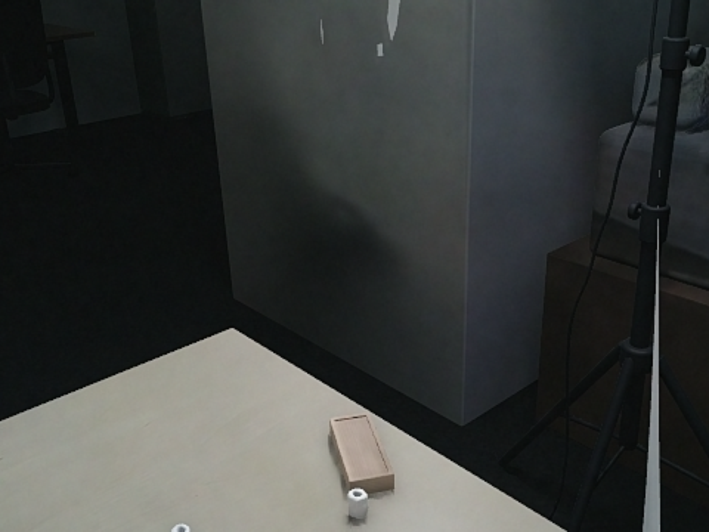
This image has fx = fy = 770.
Which object has the greater depth, the spot at (296, 82) or the wooden box at (364, 460)?
The spot at (296, 82).
From the camera, how far is the spot at (276, 114)? A rough figure will do.
8 feet.
I want to know how far the wooden box at (364, 460) is from the spot at (409, 260). A rough figure will do.
4 feet.
Depth comparison between the spot at (523, 515) and the spot at (409, 260): which is farther?
The spot at (409, 260).
Judge whether the spot at (423, 201) lies more than 10 feet away from the camera.
No.
Which of the spot at (451, 402) and the spot at (618, 507) is at the greater distance from the camera?
The spot at (451, 402).
I need the actual distance from the spot at (276, 114) to the spot at (618, 507), not the on-screen one. A rough figure will do.
5 feet.
